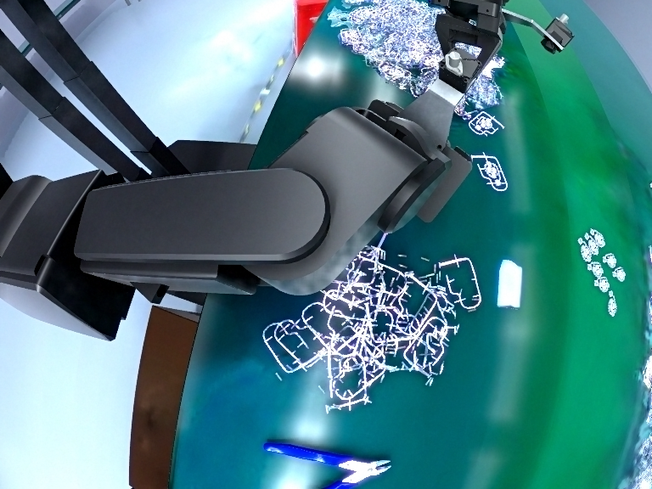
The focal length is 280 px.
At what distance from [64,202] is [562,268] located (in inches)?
19.11

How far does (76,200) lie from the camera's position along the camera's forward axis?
12.7 centimetres

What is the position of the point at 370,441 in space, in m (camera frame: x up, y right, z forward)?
(-0.194, 0.044, 0.231)

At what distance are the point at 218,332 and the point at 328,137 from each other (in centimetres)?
22.9

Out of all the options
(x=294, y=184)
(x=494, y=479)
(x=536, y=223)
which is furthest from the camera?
(x=536, y=223)

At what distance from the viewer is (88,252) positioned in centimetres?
11.7

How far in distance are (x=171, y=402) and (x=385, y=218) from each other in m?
0.786

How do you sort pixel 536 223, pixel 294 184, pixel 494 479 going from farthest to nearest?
pixel 536 223 > pixel 494 479 > pixel 294 184

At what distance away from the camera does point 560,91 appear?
351 mm

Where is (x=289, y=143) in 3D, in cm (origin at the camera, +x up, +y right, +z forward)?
(12.5, -4.5, 33.5)

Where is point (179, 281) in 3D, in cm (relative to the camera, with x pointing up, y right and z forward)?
(-1.9, -7.5, 13.2)

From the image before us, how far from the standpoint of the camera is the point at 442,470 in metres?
0.212

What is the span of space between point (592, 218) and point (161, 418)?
1042mm

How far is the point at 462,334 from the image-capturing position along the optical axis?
0.839 feet

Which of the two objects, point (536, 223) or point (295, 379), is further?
point (536, 223)

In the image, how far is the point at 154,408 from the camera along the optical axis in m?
0.605

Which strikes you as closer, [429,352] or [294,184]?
[294,184]

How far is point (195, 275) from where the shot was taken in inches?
4.75

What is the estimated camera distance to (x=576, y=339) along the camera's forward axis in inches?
9.30

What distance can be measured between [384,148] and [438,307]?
0.186m

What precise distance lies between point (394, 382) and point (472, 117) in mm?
352

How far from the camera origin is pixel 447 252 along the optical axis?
0.282 m

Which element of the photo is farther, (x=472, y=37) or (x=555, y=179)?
(x=555, y=179)
